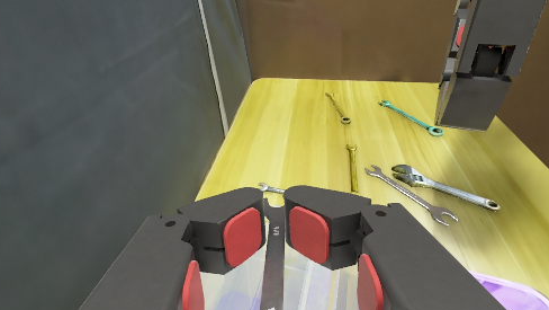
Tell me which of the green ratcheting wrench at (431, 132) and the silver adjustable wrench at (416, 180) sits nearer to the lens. The silver adjustable wrench.
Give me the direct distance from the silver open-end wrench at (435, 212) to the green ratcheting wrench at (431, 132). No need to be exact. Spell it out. Twenty-two centimetres.
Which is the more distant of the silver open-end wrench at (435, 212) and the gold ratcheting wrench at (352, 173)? The gold ratcheting wrench.
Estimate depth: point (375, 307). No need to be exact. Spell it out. Eleven centimetres.
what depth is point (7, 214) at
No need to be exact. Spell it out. Seventeen centimetres.
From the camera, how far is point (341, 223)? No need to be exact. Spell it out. Sixteen centimetres.
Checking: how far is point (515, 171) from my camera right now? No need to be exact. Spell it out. Forty-six centimetres.
